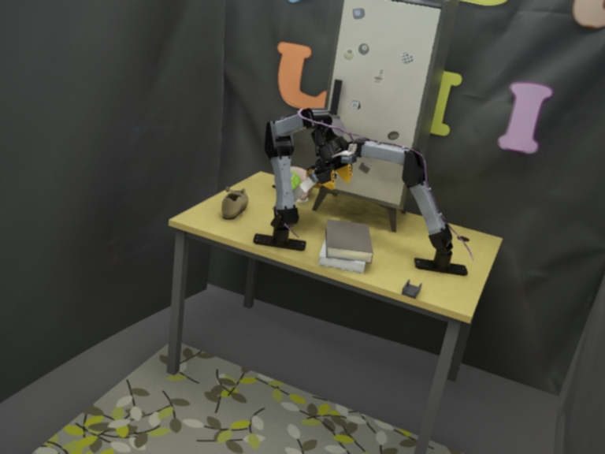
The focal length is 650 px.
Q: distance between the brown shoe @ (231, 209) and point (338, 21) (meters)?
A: 0.84
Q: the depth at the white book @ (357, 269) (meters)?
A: 2.36
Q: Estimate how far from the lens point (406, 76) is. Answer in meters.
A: 2.50
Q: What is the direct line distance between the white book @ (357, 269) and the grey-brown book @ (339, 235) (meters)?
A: 0.16
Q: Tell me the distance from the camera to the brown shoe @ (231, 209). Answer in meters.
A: 2.60
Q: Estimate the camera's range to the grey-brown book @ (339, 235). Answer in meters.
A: 2.45
